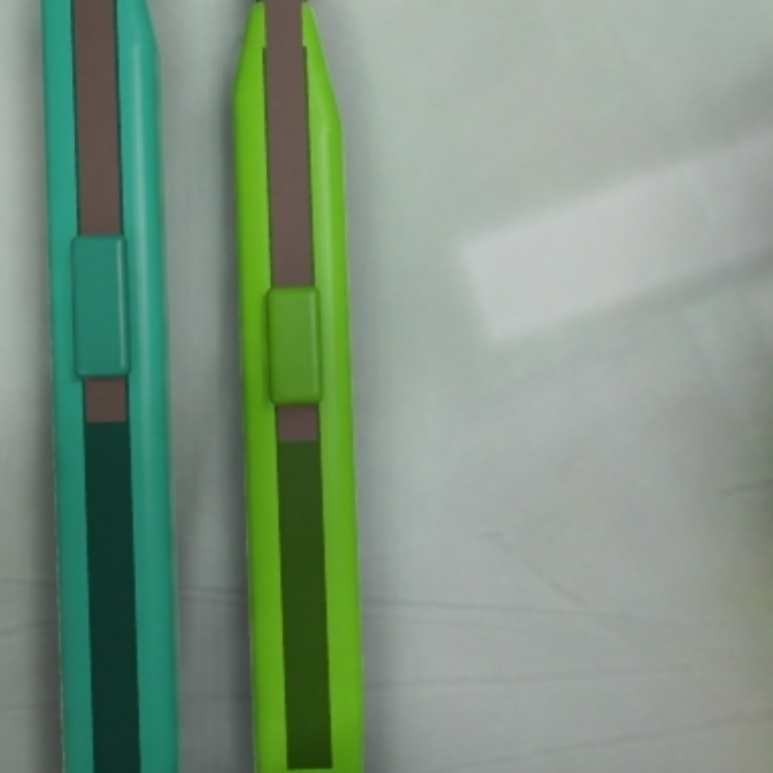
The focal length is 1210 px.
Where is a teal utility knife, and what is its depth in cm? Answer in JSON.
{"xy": [116, 711], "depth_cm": 13.8}
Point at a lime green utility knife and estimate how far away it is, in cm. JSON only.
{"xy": [305, 677], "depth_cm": 13.8}
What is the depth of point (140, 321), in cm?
14.0
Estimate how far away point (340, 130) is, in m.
0.141
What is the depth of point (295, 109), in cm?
14.0
